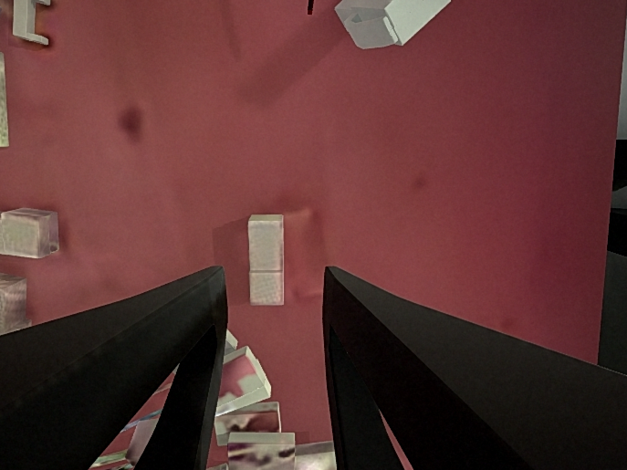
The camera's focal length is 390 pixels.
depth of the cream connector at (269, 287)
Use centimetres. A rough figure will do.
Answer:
11 centimetres
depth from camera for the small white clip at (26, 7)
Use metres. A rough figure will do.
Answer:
0.10 metres
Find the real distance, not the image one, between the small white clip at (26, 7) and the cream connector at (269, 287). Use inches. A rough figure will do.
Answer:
4 inches
